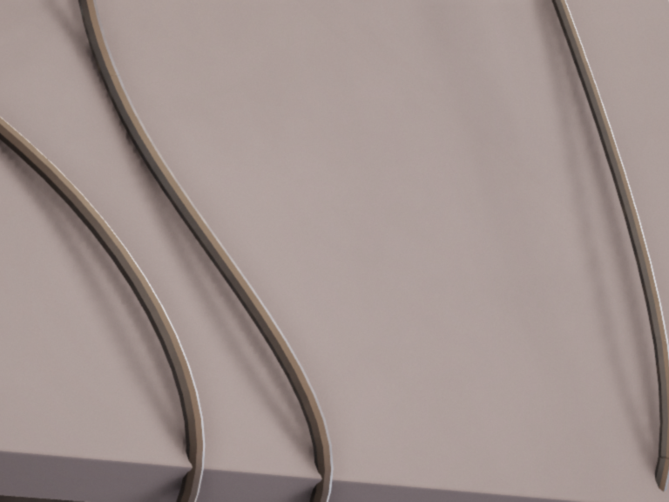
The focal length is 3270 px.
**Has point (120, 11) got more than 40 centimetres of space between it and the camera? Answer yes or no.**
yes

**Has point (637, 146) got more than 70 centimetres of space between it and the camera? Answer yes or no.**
yes

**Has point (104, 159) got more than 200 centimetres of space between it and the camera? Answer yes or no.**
no

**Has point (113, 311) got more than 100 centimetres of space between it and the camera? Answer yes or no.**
no

